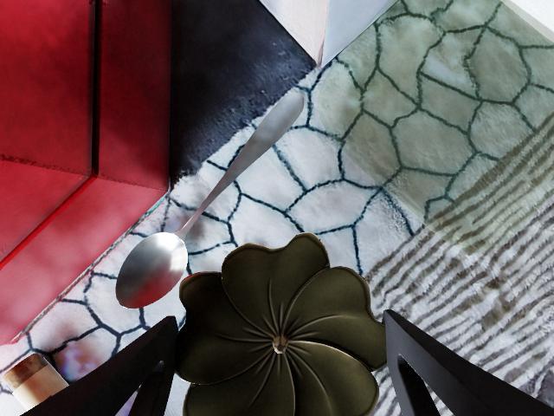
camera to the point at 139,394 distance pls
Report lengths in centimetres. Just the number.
8.7
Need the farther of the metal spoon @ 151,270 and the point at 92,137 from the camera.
metal spoon @ 151,270
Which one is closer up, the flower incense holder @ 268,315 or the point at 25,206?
point at 25,206
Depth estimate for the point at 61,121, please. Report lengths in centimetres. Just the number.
6.8
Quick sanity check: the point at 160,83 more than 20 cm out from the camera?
No.
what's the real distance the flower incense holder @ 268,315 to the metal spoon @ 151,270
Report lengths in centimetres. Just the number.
6.4
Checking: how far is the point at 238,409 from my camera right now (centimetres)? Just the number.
10.2
